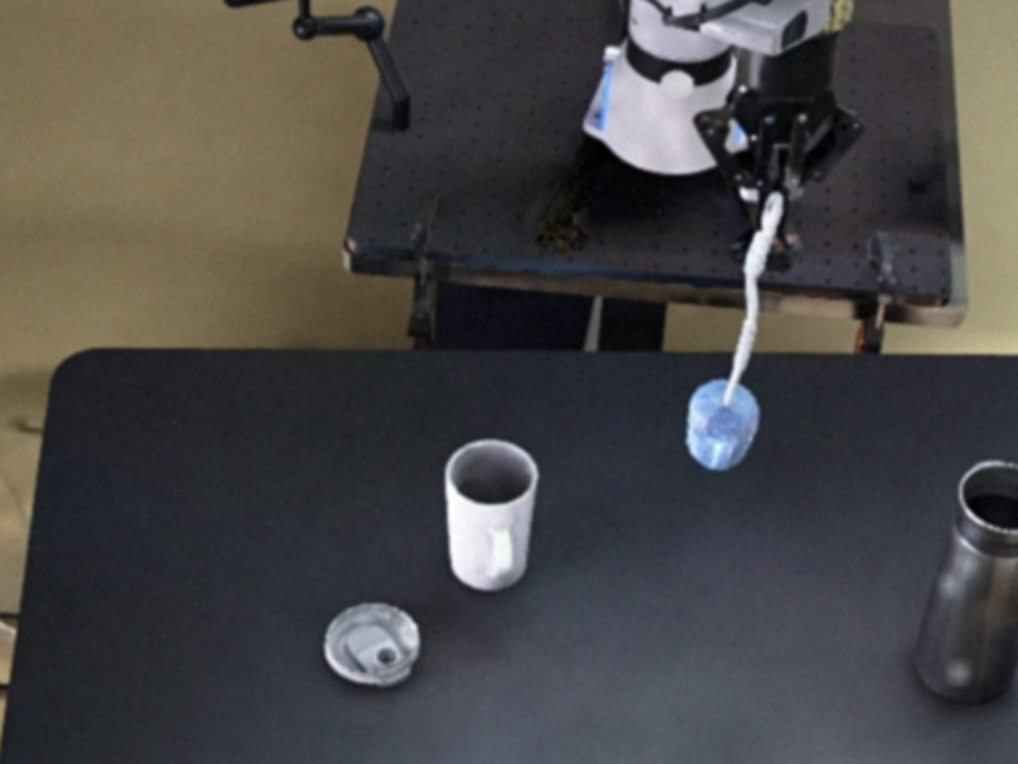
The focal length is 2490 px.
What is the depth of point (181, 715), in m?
2.256
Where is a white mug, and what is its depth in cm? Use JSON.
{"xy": [485, 475], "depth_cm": 236.1}
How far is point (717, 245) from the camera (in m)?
2.677
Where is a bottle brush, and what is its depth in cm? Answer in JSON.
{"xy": [723, 401], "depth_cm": 211.1}
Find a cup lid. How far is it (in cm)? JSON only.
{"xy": [381, 639], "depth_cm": 231.2}
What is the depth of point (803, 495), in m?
2.473
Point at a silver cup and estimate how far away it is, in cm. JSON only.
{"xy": [979, 559], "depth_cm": 216.5}
